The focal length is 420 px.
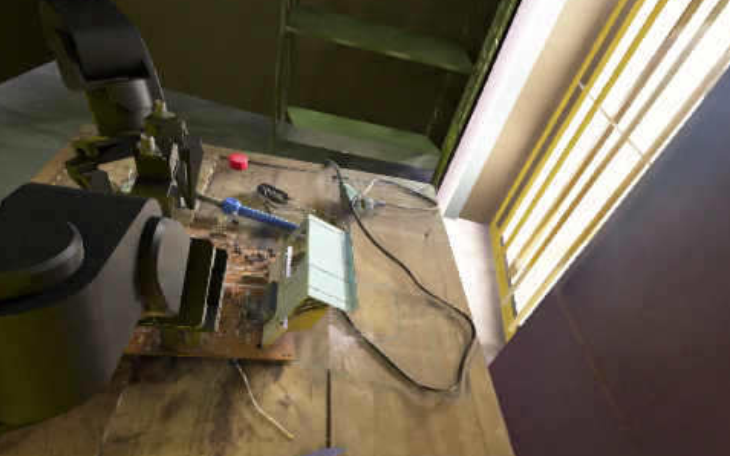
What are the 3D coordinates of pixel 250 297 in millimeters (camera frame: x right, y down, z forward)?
(-139, 85, 485)

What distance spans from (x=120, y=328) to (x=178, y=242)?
0.071m

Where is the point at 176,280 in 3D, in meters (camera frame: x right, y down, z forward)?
(-0.117, 0.034, 0.250)

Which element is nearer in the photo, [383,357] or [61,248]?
[61,248]

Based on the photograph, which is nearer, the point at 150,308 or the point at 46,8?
the point at 150,308

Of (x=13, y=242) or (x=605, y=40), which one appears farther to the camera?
(x=605, y=40)

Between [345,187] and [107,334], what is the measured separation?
0.523 metres

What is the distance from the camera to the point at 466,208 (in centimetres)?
216.1

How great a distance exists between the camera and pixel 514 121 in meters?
1.878

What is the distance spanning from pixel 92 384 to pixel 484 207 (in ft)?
6.900

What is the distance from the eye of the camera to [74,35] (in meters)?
0.373

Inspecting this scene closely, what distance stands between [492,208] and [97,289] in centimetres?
211.9

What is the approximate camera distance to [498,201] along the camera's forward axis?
211.4cm

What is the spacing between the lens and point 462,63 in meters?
1.857

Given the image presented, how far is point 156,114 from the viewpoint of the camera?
0.375 meters

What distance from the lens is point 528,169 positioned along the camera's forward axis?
6.553ft

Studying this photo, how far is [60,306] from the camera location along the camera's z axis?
0.452 feet
